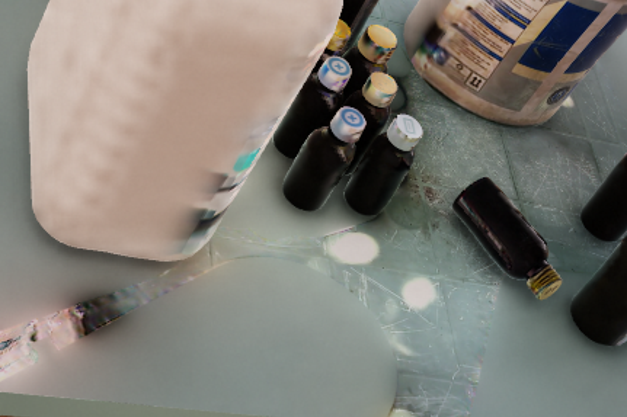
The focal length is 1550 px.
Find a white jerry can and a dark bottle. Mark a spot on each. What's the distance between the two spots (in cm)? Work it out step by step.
White jerry can: at (227, 6), depth ≈ 104.5 cm
Dark bottle: at (479, 212), depth ≈ 140.9 cm
Offset in the image plane ≈ 25.1 cm
Depth offset = 140.9 - 104.5 = 36.4 cm
Straight-line distance = sqrt(offset in the image plane^2 + depth offset^2) = sqrt(25.1^2 + 36.4^2) = 44.2 cm
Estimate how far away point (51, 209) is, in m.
1.19
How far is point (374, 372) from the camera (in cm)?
127.1
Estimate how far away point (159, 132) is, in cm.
112.3
